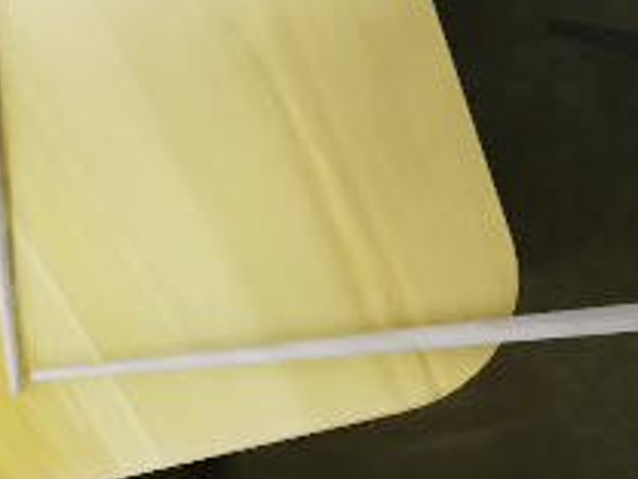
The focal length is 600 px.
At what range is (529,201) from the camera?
0.951 metres

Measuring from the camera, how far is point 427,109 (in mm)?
168

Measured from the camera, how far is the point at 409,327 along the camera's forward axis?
0.633ft

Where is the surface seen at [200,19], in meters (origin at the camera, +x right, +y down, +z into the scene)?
(-0.035, -0.059, 0.163)

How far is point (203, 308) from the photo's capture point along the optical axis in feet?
0.642

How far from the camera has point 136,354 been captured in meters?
0.204

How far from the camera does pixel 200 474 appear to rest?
1.204 metres

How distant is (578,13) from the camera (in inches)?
33.72

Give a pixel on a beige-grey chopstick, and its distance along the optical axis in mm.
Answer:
[608,320], 180 mm

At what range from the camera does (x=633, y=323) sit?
0.179 metres
